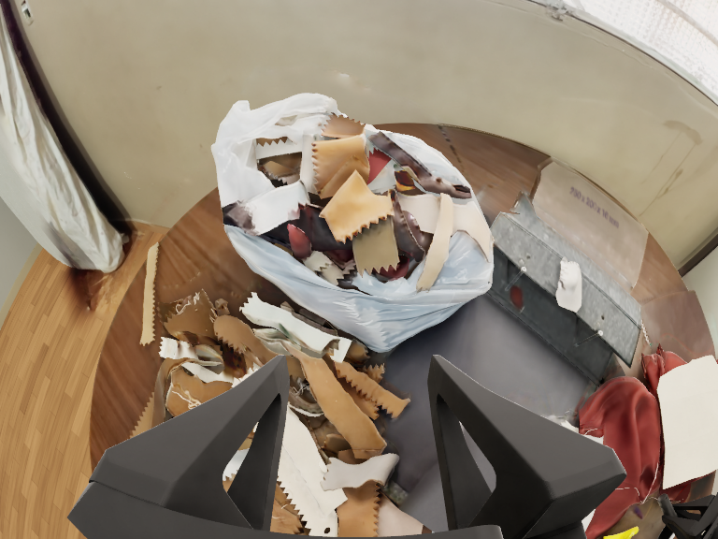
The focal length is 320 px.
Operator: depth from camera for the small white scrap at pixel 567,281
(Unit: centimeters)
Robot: 33.0 centimeters
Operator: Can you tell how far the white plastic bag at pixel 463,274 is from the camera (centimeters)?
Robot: 30.6 centimeters
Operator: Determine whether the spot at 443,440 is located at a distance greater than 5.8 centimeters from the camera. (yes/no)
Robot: Yes
